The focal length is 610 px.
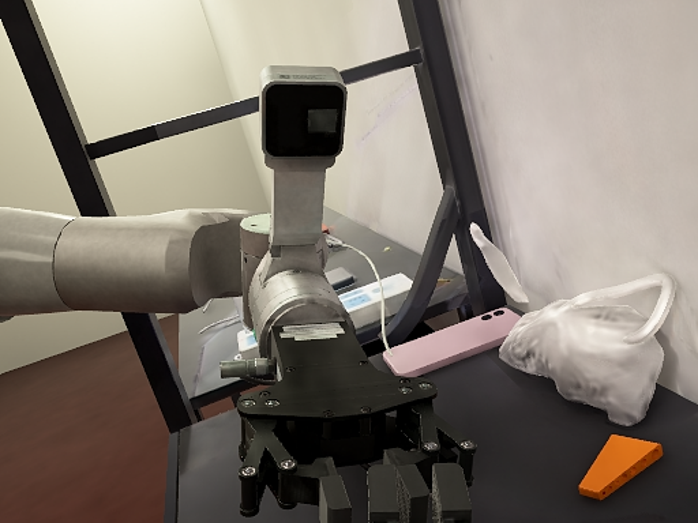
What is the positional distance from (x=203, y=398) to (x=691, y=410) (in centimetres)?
50.2

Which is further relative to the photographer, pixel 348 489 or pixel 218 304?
pixel 218 304

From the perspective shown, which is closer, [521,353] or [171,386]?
[521,353]

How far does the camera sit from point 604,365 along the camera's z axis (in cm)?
46.3

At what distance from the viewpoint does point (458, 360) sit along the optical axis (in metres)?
0.620

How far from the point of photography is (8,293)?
1.514ft

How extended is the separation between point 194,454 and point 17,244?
0.862 ft

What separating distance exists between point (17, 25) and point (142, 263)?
0.280 m

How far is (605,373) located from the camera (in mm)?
462

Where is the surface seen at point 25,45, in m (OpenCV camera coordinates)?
(-0.292, -0.195, 0.553)

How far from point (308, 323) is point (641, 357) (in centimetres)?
26.3

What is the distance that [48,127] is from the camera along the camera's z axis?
57.0 centimetres

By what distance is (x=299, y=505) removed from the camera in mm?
472

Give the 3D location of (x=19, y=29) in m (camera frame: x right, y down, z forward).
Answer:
(-0.295, -0.208, 0.549)

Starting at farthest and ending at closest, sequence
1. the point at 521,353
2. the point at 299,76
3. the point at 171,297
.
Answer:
the point at 521,353 → the point at 171,297 → the point at 299,76

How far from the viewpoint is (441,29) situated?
63.6cm

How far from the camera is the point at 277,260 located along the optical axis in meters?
0.385
